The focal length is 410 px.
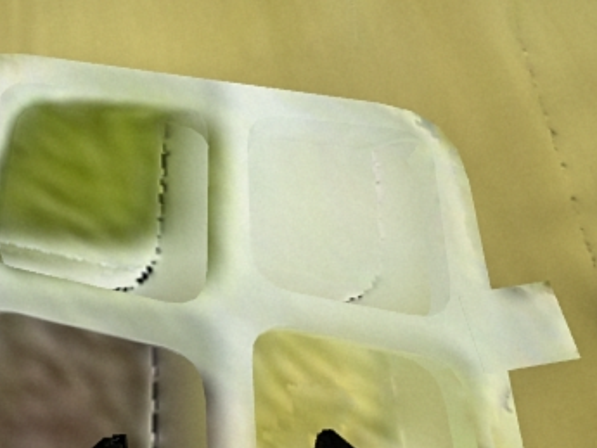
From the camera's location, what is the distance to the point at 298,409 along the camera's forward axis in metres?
0.113

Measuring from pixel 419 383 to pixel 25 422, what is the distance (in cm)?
11.5

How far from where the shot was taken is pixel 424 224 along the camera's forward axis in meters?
0.144

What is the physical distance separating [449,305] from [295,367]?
0.153 ft

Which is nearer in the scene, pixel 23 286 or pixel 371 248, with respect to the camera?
pixel 23 286

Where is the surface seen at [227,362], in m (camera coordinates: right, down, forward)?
(-0.019, 0.037, 0.104)

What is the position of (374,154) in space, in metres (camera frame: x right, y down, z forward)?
(0.025, -0.023, 0.154)

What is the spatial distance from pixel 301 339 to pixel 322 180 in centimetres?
5.6

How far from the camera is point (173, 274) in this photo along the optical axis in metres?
0.124

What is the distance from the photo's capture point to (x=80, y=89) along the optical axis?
13.5cm

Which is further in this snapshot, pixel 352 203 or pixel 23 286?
pixel 352 203

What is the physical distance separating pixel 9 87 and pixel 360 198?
124 mm

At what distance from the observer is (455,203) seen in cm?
13.6

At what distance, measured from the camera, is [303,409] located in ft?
0.372

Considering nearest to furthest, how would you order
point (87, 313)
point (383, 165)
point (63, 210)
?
point (87, 313) → point (63, 210) → point (383, 165)

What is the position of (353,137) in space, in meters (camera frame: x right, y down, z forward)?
(0.018, -0.028, 0.149)

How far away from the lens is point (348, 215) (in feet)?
0.468

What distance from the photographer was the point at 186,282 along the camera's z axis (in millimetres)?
124

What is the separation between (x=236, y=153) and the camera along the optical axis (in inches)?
5.21

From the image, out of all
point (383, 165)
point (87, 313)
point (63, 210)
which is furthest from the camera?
point (383, 165)

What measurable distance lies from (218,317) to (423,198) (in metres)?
0.080

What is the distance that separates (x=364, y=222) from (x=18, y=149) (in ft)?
0.401

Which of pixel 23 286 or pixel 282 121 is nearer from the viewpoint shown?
pixel 23 286
